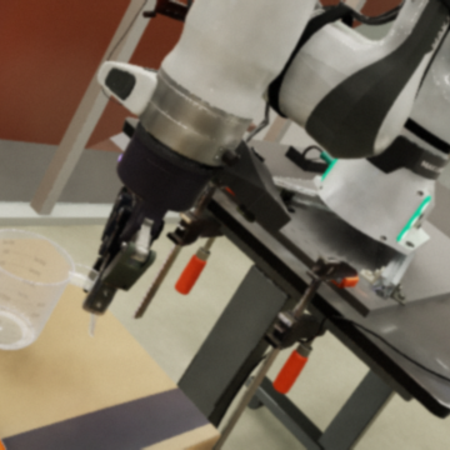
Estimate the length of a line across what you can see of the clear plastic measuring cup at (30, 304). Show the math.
Physical size ≈ 10.1 cm
Endpoints: (28, 344), (34, 233)
Apparent size = sqrt((34 - 28)^2 + (344 - 233)^2) = 111 px
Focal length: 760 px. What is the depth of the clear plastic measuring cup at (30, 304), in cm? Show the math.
Distance = focal length * physical size / apparent size = 760 * 10.1 / 111 = 69.2 cm
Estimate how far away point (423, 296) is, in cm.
109.6
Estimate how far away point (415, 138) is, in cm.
101.4
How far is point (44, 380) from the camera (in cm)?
68.0
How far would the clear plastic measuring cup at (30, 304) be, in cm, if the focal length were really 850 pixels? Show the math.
Distance = focal length * physical size / apparent size = 850 * 10.1 / 111 = 77.3 cm
